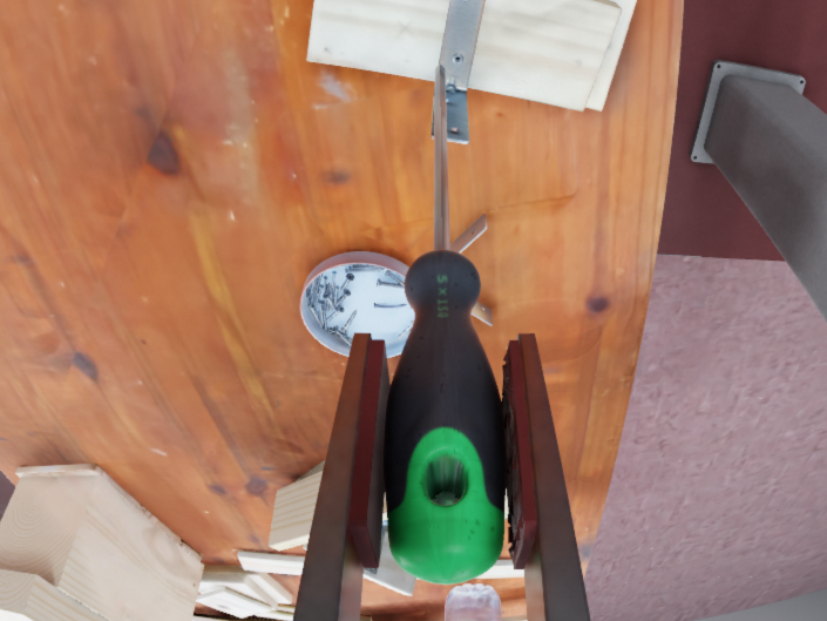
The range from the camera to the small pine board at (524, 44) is 293 mm.
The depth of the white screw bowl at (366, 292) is 432 mm.
